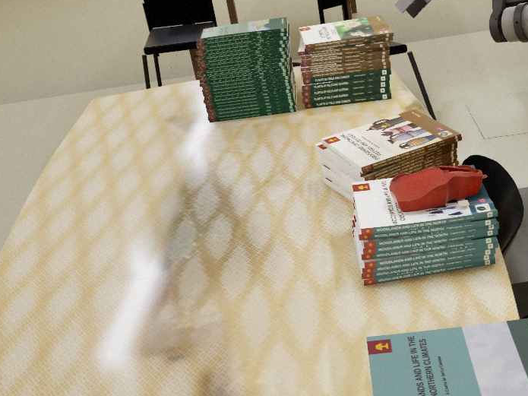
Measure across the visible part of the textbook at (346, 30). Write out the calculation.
True size ≈ 27.3 cm
Edge pixels: (301, 37), (388, 25)
Apparent size = √((388 − 301)² + (37 − 25)²) = 88 px
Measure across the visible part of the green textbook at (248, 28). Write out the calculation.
True size ≈ 27.2 cm
Edge pixels: (202, 34), (287, 24)
Apparent size = √((287 − 202)² + (34 − 24)²) = 86 px
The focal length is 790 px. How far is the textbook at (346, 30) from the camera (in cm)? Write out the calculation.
Distance from the camera = focal length × true size ÷ apparent size = 790 × 27.3 ÷ 88 = 245.1 cm
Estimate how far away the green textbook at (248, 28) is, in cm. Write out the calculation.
Distance from the camera = focal length × true size ÷ apparent size = 790 × 27.2 ÷ 86 = 249.9 cm
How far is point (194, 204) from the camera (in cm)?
199.1
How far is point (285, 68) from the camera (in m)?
2.409
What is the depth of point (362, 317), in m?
1.509
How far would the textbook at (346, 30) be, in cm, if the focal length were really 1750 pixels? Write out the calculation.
Distance from the camera = focal length × true size ÷ apparent size = 1750 × 27.3 ÷ 88 = 542.9 cm
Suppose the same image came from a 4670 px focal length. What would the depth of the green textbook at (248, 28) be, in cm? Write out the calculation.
Distance from the camera = focal length × true size ÷ apparent size = 4670 × 27.2 ÷ 86 = 1477.0 cm
